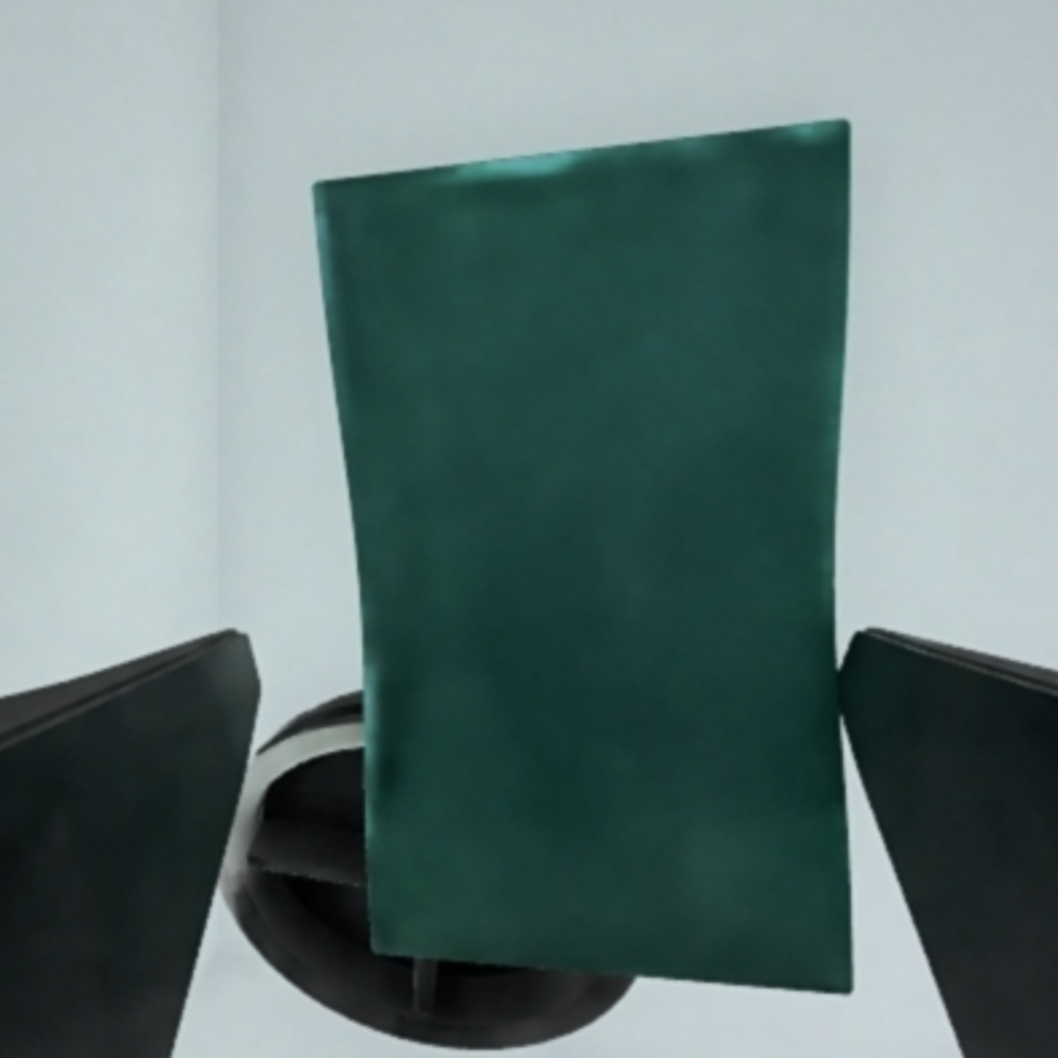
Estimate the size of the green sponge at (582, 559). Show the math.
Actual size ≈ 11.0 cm
Edges: (581, 150), (584, 971)
Apparent size = √((584 − 581)² + (971 − 150)²) = 821 px
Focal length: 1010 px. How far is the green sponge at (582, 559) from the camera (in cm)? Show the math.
Distance = focal length × actual size ÷ apparent size = 1010 × 11.0 ÷ 821 = 13.5 cm
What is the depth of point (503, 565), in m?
0.137
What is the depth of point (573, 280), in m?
0.129
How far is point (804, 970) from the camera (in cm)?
13.5
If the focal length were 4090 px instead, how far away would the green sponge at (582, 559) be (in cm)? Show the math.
Distance = focal length × actual size ÷ apparent size = 4090 × 11.0 ÷ 821 = 54.8 cm
